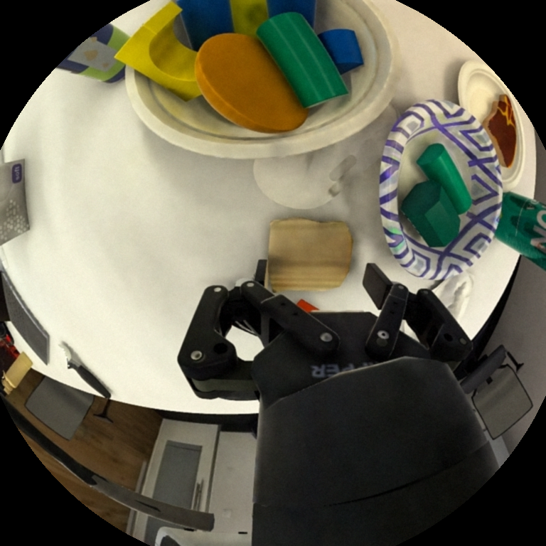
Relative to the yellow block near (178, 74), the beige striped slab near (301, 249) is further back by ten centimetres.
Relative to point (229, 375), point (486, 362) is further back by seventy-two centimetres.
Relative to point (282, 146), point (484, 258) is further back by eight centimetres.
Relative to the orange block near (233, 63), point (248, 315) is further back by six centimetres.
From where the picture was taken, the green block near (298, 64) is about seven centimetres away.
Measured from the camera, point (166, 160) is thirteen centimetres away.
Relative to the camera, point (305, 288) sits at a depth of eighteen centimetres.
